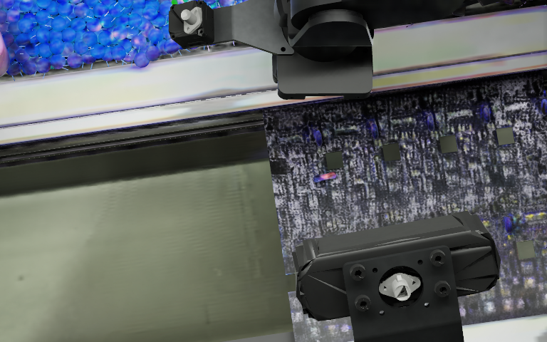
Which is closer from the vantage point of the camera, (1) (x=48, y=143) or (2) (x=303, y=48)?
(2) (x=303, y=48)

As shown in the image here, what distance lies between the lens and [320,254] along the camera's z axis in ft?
2.649

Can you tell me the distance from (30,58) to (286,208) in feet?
0.747

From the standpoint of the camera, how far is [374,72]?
133.4cm

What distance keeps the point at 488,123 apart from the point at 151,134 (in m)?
0.256

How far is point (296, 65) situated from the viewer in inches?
47.45

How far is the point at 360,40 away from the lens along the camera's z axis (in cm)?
114.3

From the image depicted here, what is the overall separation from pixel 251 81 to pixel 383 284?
54.6cm

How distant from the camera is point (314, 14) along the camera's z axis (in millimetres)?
1120

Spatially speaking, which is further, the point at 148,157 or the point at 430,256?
the point at 148,157

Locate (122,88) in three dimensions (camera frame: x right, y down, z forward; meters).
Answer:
(-0.115, -0.063, 1.337)

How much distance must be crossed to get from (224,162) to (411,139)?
0.184 metres

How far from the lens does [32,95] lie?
1338mm

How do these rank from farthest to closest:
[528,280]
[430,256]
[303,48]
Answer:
[528,280] > [303,48] > [430,256]

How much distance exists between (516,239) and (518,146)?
0.237 ft

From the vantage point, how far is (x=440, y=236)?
2.638 ft

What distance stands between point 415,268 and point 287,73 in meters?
0.419

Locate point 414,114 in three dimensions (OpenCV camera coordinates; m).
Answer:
(0.107, -0.043, 1.334)

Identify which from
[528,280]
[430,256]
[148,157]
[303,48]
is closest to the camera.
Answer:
[430,256]

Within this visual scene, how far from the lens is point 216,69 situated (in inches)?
52.71

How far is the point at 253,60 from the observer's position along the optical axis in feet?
4.395

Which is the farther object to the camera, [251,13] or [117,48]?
[117,48]

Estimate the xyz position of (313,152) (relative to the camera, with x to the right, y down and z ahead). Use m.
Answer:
(0.030, -0.014, 1.329)
